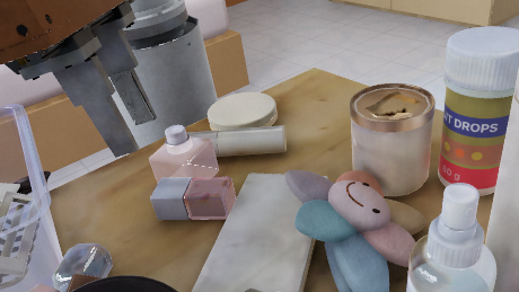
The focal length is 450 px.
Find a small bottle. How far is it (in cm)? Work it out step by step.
Pixel: (207, 194)
Endpoints: (209, 177), (209, 218)
Span in pixels = 218 - 177 = 41 px
Actual span ≈ 3.4 cm
Distance from the camera = focal length × actual span / span in pixels = 450 × 3.4 / 41 = 37.3 cm
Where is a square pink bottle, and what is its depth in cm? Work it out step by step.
Pixel: (187, 155)
Endpoints: (149, 160), (215, 153)
Span in pixels = √((215 - 149)² + (160 - 153)²) = 66 px
Actual span ≈ 5.7 cm
Distance from the camera = focal length × actual span / span in pixels = 450 × 5.7 / 66 = 38.9 cm
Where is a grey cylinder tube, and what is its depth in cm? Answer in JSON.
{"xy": [260, 141], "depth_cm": 41.2}
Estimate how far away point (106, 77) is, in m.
0.266
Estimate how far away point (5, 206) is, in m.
0.347
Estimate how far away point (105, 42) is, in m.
0.303
